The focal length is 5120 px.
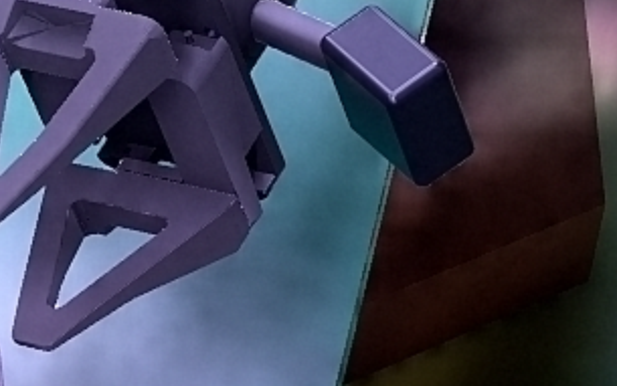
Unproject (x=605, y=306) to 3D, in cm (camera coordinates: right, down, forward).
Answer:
(16.5, 6.3, 284.4)

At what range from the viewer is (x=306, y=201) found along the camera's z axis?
175.1cm

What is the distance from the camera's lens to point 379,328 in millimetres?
2760

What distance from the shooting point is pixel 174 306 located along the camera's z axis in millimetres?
1707

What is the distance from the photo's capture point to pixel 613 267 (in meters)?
2.867

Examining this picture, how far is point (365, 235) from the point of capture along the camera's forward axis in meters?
1.742

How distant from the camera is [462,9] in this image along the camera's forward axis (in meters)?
2.920

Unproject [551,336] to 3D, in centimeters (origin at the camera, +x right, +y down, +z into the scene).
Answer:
(13.4, 7.9, 282.2)

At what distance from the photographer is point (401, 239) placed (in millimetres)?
2776

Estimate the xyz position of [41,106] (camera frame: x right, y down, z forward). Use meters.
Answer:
(-0.084, -0.027, 1.610)

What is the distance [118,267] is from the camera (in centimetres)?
158.5

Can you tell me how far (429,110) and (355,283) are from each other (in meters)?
0.193

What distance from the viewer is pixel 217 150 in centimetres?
158.1

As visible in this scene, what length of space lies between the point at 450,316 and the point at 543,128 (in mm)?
131

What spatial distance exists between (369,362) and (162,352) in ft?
3.572
